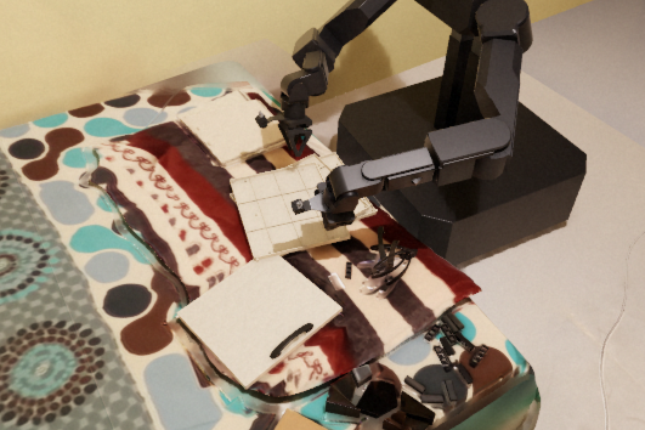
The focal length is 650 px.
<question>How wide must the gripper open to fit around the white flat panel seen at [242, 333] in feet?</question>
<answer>0.9 feet</answer>
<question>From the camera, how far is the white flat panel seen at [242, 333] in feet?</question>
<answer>The depth is 4.6 feet.</answer>
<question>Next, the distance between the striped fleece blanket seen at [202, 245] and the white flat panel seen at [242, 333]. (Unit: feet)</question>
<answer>About 0.9 feet.</answer>
